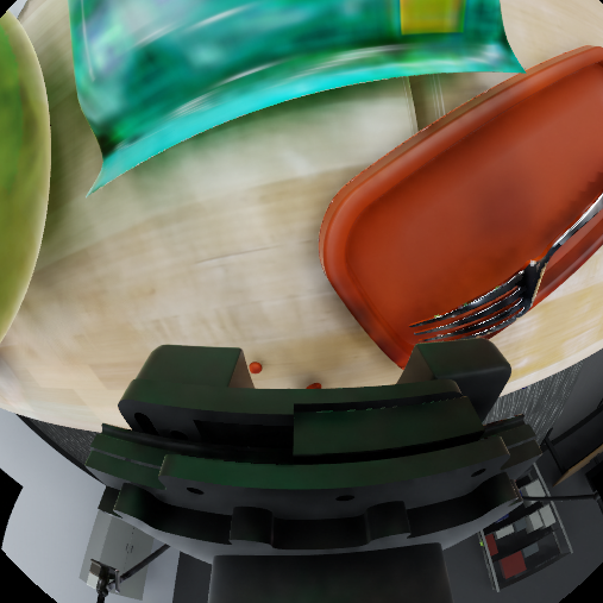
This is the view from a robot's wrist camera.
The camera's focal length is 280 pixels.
The camera is separated from the silver fork near (529, 275) by 95 millimetres.
The spot at pixel (402, 313) is at a depth of 136 millimetres.
The distance between the lens and the spot at pixel (516, 68) is 54 millimetres.
The image puts the spot at pixel (14, 360) at a depth of 178 millimetres.
Seen from the camera, the spot at pixel (52, 258) lies at a depth of 120 millimetres.
The spot at pixel (516, 68) lies at a distance from the spot at pixel (79, 397) of about 364 millimetres.
The depth gap between the spot at pixel (127, 334) and the farther spot at pixel (79, 397) is 45 millimetres.
The range from the camera to the spot at pixel (525, 271) is 93 millimetres.
